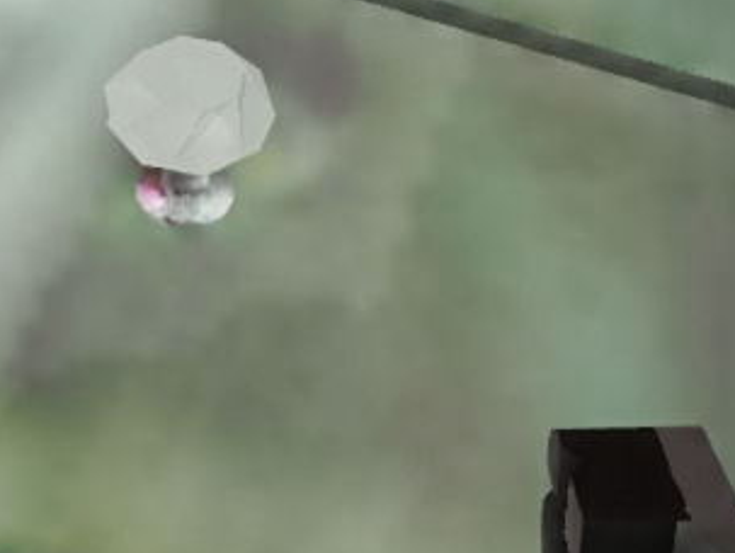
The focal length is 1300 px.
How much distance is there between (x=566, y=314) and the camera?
0.221m

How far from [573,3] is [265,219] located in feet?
0.301

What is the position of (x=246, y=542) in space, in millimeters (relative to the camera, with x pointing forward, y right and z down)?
(187, -17, 38)

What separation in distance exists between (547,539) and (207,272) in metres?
0.098

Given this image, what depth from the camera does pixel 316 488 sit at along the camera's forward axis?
0.635 feet

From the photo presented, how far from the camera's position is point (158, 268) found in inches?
8.46

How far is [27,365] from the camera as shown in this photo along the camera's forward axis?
0.655 ft

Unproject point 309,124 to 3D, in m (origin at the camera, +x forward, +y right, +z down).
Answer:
(0.240, -0.011, -0.028)

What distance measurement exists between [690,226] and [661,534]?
0.131 meters

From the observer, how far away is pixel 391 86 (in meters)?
0.250

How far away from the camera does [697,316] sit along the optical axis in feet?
0.738

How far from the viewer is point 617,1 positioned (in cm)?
27.6

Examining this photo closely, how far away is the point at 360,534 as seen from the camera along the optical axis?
0.190 m

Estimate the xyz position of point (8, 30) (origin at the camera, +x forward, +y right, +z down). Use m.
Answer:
(0.245, -0.069, -0.047)

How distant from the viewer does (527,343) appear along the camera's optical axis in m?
0.216
